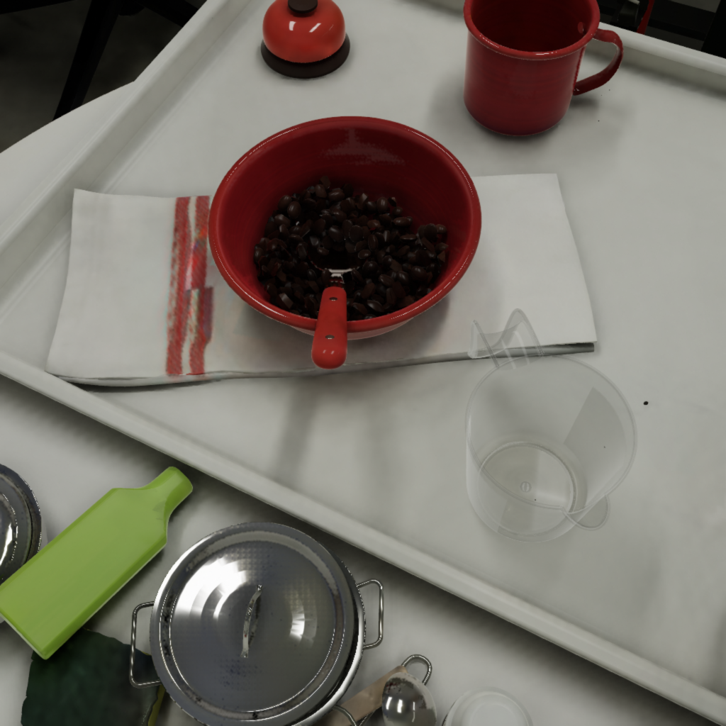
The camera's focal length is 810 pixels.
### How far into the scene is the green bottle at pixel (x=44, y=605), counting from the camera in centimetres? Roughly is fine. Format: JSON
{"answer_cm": 41}

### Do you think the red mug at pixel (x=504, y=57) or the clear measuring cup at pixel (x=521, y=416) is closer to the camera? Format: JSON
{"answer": "clear measuring cup"}

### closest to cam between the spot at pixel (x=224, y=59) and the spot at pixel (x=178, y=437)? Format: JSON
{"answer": "spot at pixel (x=178, y=437)"}

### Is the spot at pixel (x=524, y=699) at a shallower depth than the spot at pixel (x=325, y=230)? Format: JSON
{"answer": true}

